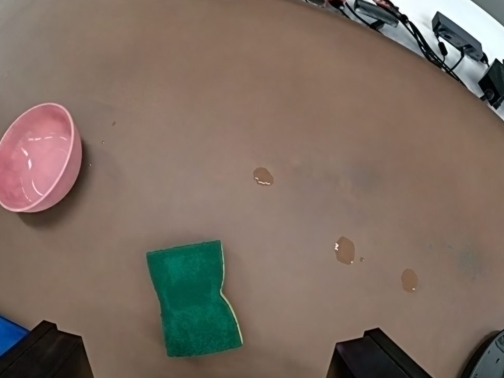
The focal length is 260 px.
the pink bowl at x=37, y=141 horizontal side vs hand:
Left.
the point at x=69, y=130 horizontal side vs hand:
Left.
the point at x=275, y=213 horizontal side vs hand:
Right.
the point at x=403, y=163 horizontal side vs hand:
Right.
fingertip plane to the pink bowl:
8.8 in.
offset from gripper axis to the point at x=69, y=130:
7.3 in left; 4.3 in up.
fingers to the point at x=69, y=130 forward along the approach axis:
8.6 in.
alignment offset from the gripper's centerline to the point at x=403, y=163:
9.2 in right; 2.7 in up.
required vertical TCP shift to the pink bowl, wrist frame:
3.9 in up.
